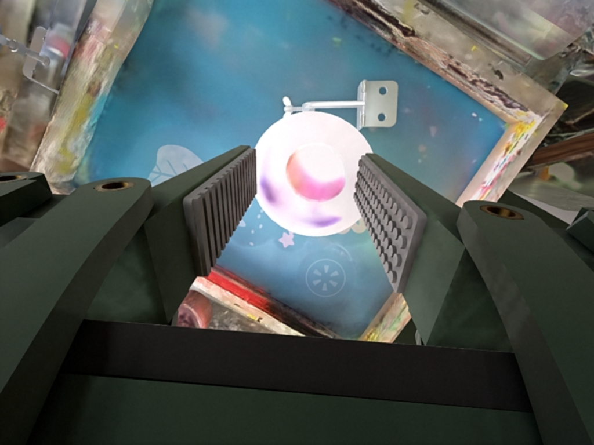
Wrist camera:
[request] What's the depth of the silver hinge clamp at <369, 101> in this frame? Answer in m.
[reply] 0.314
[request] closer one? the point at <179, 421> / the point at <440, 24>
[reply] point at <179, 421>
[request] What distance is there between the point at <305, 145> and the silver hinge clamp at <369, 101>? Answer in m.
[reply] 0.253
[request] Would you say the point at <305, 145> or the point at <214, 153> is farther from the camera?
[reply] point at <214, 153>
